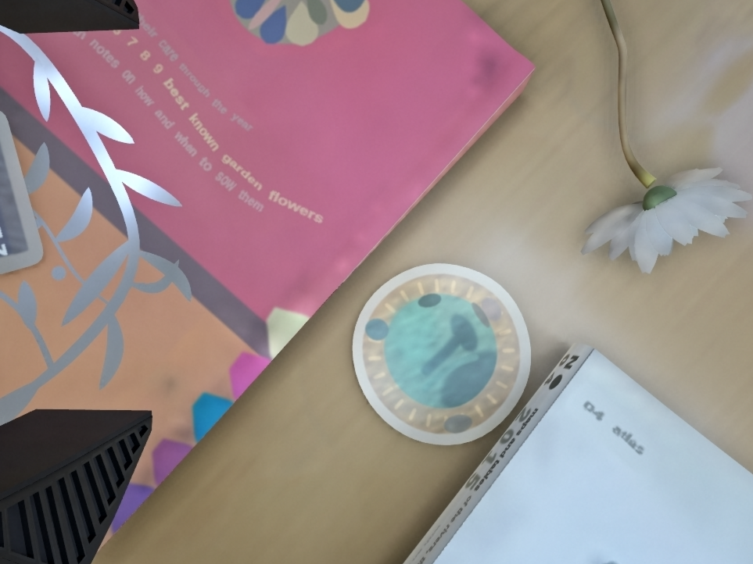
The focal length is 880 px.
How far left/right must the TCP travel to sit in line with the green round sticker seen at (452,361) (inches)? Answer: right by 2.9 inches
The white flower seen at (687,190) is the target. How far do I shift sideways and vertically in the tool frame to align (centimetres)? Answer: right by 15.4 centimetres; up by 1.0 centimetres
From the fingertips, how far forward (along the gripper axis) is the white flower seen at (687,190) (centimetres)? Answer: about 11.7 centimetres
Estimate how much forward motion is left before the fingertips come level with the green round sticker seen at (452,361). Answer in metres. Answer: about 0.111 metres
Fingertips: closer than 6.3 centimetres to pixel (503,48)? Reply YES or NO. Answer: NO
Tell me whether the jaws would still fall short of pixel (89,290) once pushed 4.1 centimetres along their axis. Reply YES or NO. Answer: YES
